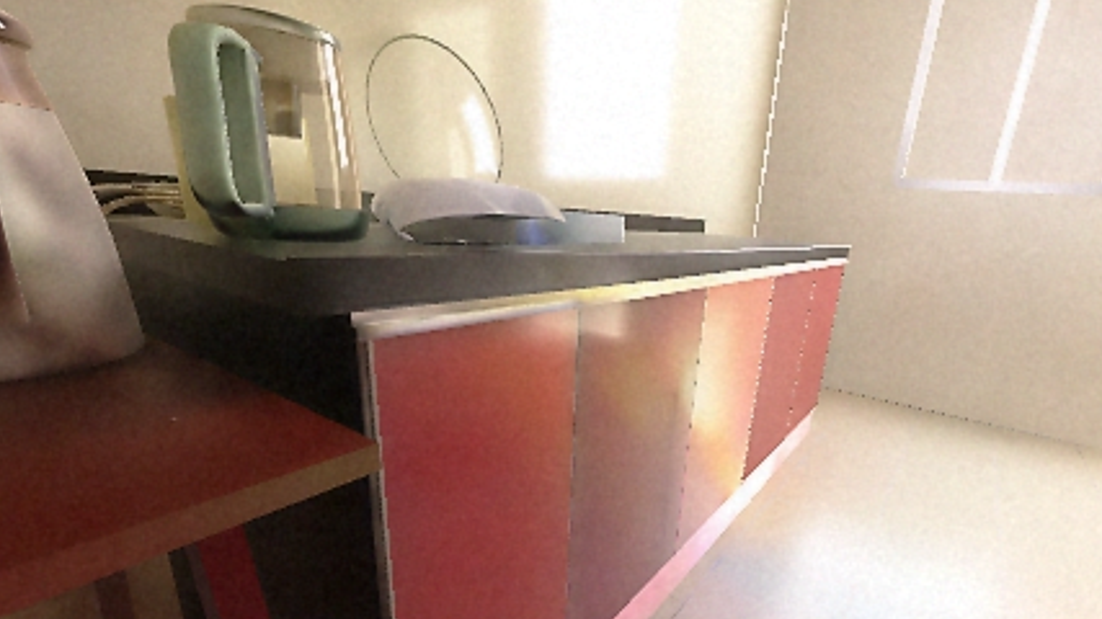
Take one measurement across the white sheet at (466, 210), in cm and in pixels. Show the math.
Physical size ~ 20.9 cm
Opposite edges: (371, 210), (560, 210)
Size in pixels = 560 - 371 = 189 px
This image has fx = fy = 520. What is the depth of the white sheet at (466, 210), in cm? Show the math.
Depth = focal length * physical size / size in pixels = 520 * 20.9 / 189 = 57.5 cm
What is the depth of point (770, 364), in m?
1.409
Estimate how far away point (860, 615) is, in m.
1.148
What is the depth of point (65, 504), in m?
0.233
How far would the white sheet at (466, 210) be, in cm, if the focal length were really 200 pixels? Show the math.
Depth = focal length * physical size / size in pixels = 200 * 20.9 / 189 = 22.1 cm
